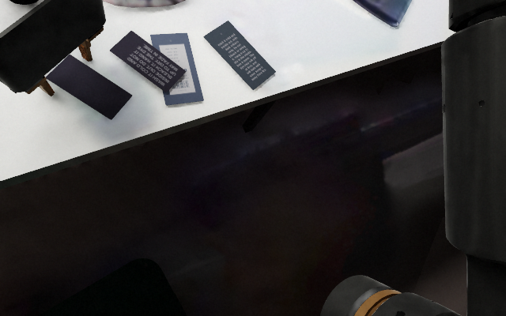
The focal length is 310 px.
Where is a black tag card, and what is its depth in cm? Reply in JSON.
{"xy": [234, 47], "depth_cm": 52.2}
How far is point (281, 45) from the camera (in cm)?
55.4
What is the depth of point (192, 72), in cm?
48.8
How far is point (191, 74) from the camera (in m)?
0.487
